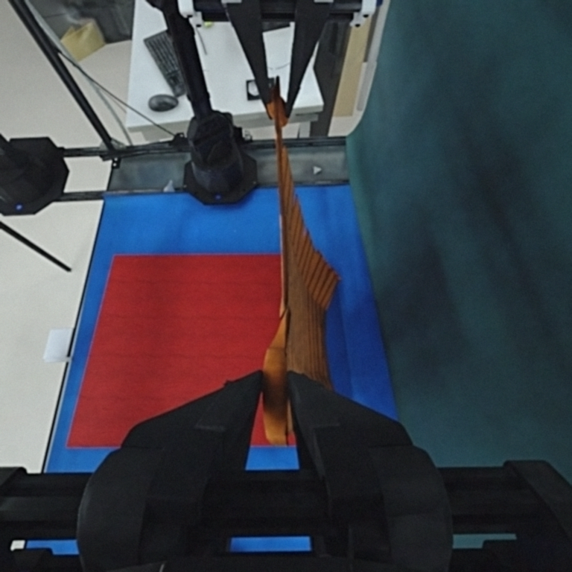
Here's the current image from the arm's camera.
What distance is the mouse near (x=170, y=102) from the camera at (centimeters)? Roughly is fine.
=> 99 centimeters, roughly.
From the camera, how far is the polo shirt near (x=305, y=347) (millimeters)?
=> The depth is 460 millimeters.
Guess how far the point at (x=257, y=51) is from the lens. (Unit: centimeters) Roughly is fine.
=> About 24 centimeters.
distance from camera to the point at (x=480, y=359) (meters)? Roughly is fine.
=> Roughly 0.38 meters.
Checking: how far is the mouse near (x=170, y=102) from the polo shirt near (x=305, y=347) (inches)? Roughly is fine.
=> Looks like 38 inches.
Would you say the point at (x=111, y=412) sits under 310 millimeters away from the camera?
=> no
